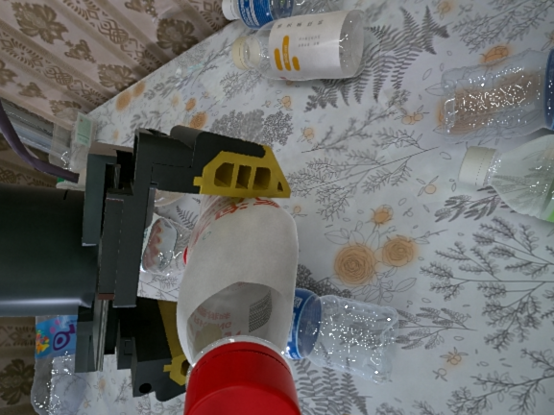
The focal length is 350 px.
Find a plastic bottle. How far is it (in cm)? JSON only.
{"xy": [349, 350], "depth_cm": 27.1}
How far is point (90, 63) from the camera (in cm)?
58.7
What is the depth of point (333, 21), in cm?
34.4
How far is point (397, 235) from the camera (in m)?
0.328
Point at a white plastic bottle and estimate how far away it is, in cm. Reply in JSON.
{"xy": [222, 299], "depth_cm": 11.2}
